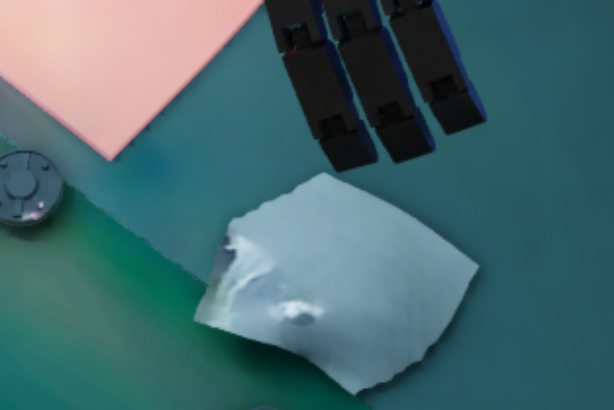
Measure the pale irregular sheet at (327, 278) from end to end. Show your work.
True size ≈ 20.4 cm
Opposite edges: (227, 231), (443, 332)
Size in the image = √((443 - 227)² + (332 - 231)²) = 238 px
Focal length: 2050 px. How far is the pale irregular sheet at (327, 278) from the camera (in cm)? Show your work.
Distance from the camera = focal length · true size / size in the image = 2050 · 20.4 / 238 = 175.7 cm
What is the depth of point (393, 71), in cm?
123.2
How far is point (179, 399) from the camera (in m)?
1.708
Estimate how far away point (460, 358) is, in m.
1.713
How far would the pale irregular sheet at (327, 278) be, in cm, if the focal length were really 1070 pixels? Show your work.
Distance from the camera = focal length · true size / size in the image = 1070 · 20.4 / 238 = 91.7 cm
